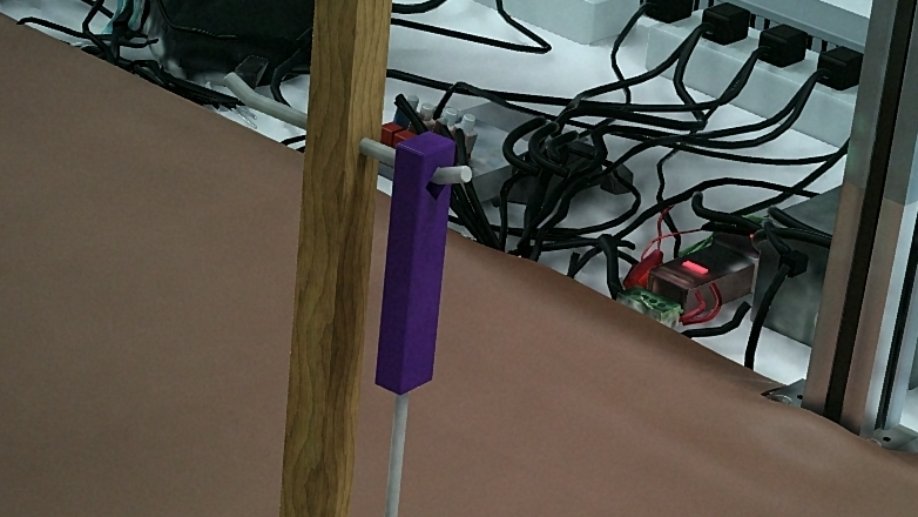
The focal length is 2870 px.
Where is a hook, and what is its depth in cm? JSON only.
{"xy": [398, 368], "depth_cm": 106.7}
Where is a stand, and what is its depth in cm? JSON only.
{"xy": [348, 68], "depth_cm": 103.7}
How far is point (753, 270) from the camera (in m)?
1.71
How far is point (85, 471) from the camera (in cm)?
142.2
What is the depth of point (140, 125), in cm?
181.6
